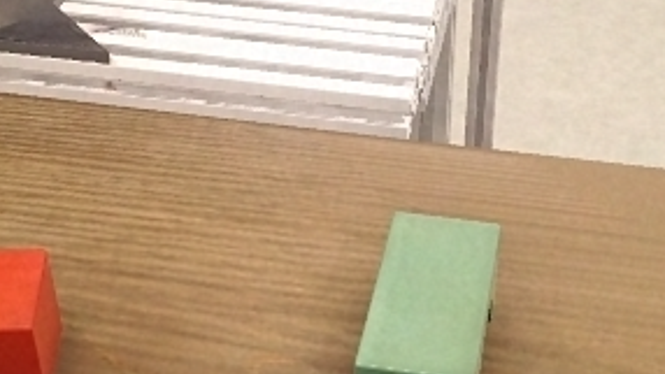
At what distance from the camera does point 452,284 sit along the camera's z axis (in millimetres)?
368

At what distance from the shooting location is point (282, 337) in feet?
1.30

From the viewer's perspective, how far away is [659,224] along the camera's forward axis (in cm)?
43.0

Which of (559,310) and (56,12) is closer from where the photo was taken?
(559,310)

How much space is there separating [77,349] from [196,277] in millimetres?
42

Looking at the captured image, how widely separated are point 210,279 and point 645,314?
0.13 metres

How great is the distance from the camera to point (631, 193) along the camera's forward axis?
44.1cm

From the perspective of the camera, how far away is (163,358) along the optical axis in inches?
15.35

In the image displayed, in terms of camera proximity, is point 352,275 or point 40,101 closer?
point 352,275

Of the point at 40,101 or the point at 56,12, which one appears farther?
the point at 56,12

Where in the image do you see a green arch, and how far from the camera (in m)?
(408,326), 0.356 m

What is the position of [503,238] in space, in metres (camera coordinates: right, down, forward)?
(0.052, 0.016, 0.426)

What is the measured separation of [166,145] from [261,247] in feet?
0.20

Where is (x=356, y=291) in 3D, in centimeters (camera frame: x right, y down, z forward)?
(0.7, 3.1, 40.9)

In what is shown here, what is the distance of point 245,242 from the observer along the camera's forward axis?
0.43 meters

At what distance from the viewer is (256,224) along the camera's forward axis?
0.43 metres

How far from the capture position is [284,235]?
1.405 ft

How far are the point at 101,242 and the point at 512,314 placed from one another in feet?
0.41
